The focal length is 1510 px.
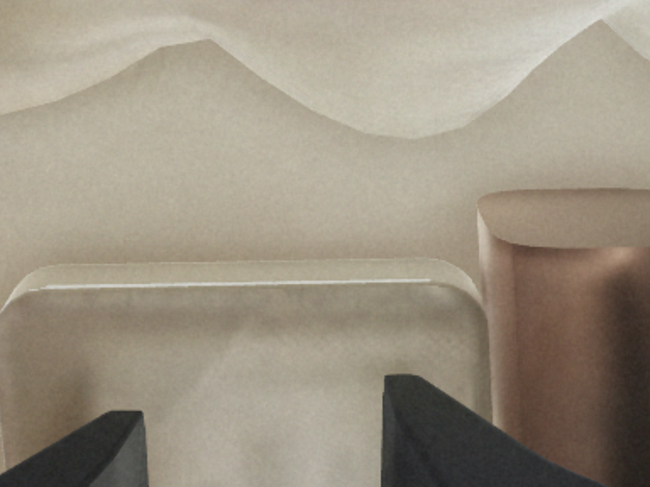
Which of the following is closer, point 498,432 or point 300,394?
point 498,432

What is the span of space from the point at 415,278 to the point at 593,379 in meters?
0.019

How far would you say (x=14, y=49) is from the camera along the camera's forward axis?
0.113 metres

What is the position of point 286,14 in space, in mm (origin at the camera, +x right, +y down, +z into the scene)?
(-2, -14, 92)

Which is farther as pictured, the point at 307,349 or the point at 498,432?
the point at 307,349

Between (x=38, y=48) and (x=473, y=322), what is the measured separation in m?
0.045

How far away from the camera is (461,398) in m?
0.135

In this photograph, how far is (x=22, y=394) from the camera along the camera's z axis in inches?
5.29

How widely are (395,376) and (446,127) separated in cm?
3.0

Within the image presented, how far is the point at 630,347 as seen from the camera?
0.126 m

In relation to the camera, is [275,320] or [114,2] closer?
[114,2]

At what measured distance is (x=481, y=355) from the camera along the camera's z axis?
0.439 ft

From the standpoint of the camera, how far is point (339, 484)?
0.137 m

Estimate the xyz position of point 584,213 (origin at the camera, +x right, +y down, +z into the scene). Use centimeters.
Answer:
(2.3, -0.3, 13.3)

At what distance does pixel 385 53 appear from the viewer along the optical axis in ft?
0.329

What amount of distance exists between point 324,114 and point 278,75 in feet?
0.044

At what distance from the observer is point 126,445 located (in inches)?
4.20
